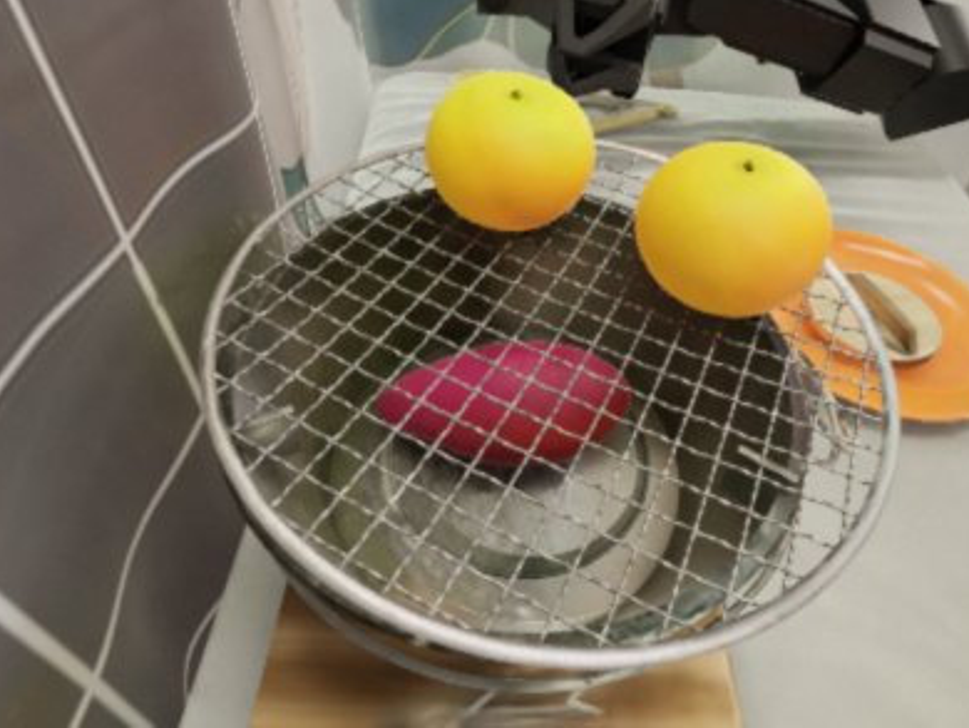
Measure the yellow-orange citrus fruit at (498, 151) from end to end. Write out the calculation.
Real size ≈ 7.2 cm
Endpoints: (424, 151), (596, 151)
Size in the image = 596 - 424 = 172 px
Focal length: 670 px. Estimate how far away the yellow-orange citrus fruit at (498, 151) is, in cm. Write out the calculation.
Depth = focal length · real size / size in the image = 670 · 7.2 / 172 = 28.0 cm
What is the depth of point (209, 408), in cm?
21.1
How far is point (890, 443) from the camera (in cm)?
22.6
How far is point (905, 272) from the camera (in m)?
0.557
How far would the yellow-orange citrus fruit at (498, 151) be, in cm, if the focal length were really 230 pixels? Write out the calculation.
Depth = focal length · real size / size in the image = 230 · 7.2 / 172 = 9.6 cm
